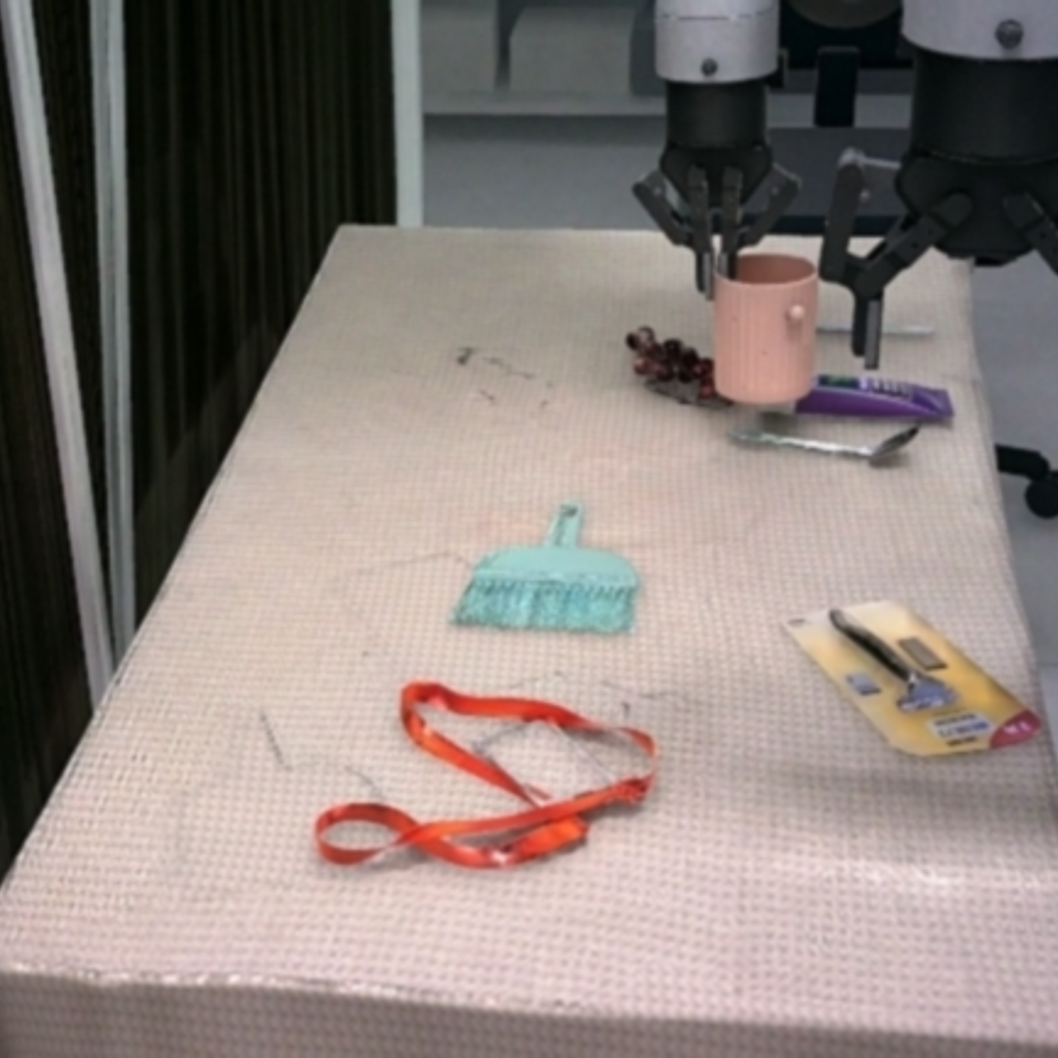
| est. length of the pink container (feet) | 0.4 |
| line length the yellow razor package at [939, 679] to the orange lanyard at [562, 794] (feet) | 0.9 |
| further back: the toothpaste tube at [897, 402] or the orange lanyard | toothpaste tube |
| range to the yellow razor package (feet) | 4.3 |
